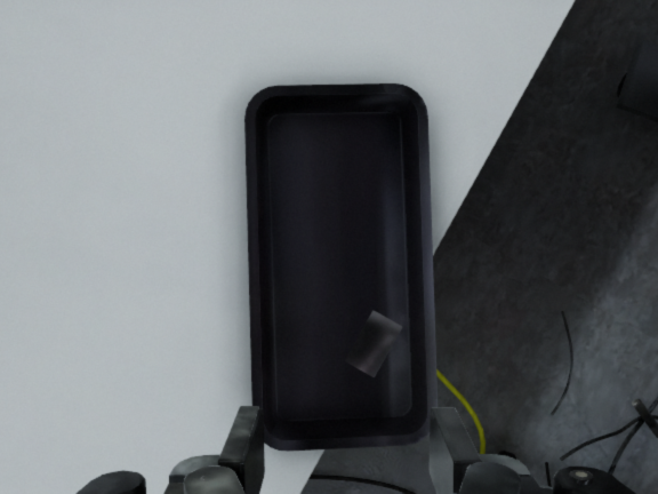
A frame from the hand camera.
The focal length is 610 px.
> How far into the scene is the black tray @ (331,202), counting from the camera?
0.42 meters
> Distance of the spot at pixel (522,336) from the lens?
1.22 meters
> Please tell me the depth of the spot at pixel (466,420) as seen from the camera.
1.21 meters
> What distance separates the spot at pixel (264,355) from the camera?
0.40 meters
